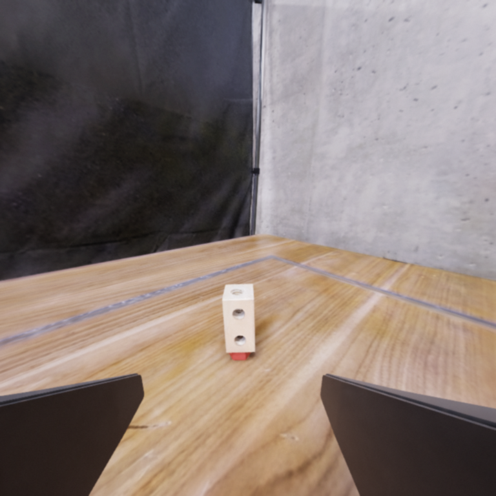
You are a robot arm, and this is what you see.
<question>Would the tool's pointing direction hit within 1 cm of the wooden block?</question>
<answer>no</answer>
<question>How far ahead, along the approach direction, is the wooden block from the gripper fingers?</question>
<answer>9.3 cm</answer>
<question>Estimate how much forward motion is left before the fingertips draw even with the spot at pixel [464, 301].</question>
<answer>21.4 cm</answer>
